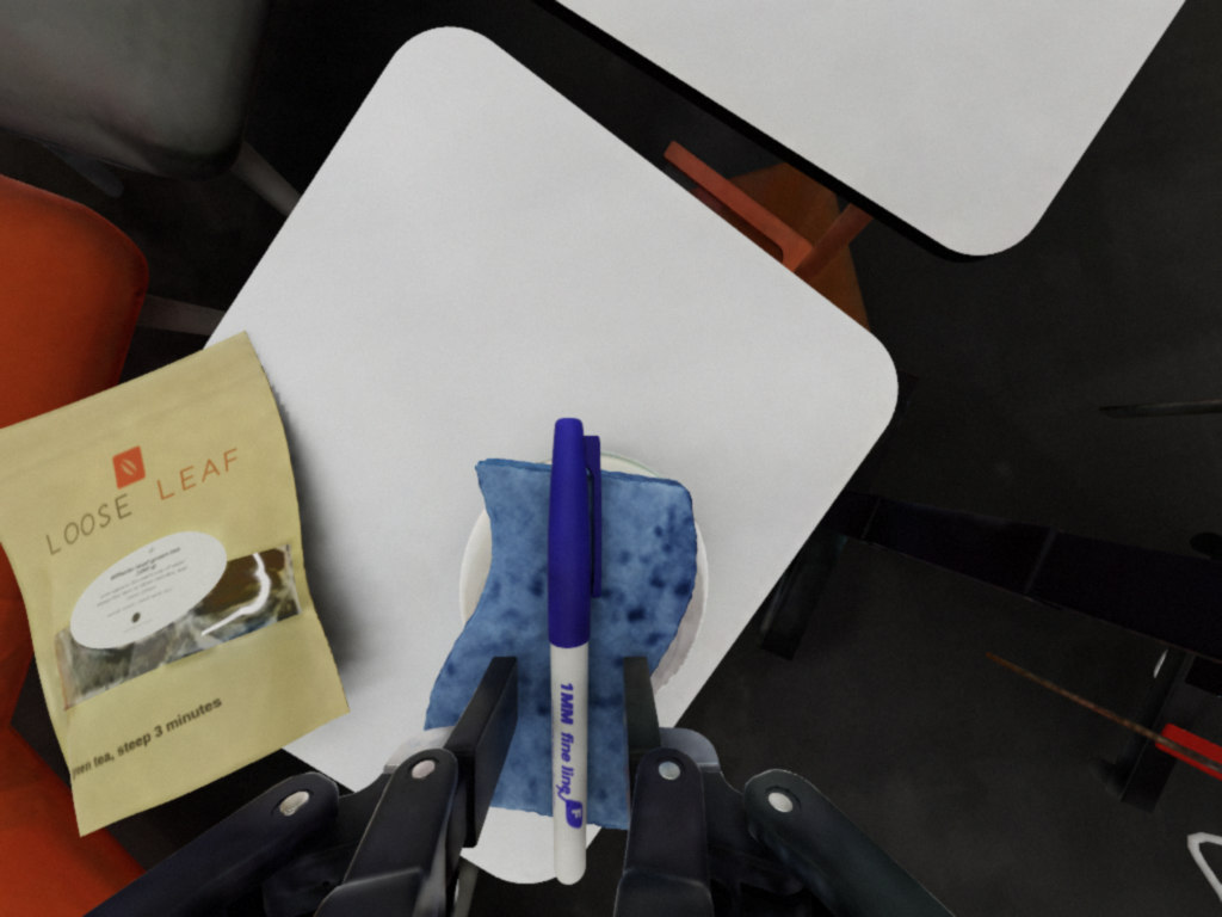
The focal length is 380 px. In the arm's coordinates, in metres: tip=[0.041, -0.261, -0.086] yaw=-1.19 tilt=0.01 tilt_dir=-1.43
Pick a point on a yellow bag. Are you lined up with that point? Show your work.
Yellow bag: at (147, 497)
Spot straight below the gripper: (572, 681)
Error right in the picture ≈ -0.243 m
Error up in the picture ≈ 0.044 m
Picture right, in the arm's axes = (cos(yaw), sin(yaw)) = (cos(-1.19), sin(-1.19)) = (0.372, -0.928)
Picture up, in the arm's axes = (-sin(yaw), cos(yaw)) = (0.928, 0.372)
Move = error right * picture right + error up * picture up = -0.243 * (0.372, -0.928) + 0.044 * (0.928, 0.372) = (-0.050, 0.242) m
New position = tip + move = (0.041, -0.261) + (-0.050, 0.242) = (-0.009, -0.019) m
Length of the move = sqrt((-0.050)^2 + 0.242^2) = 0.247 m
Lined up (within 0.02 m)? 0.247 >= 0.02, so no
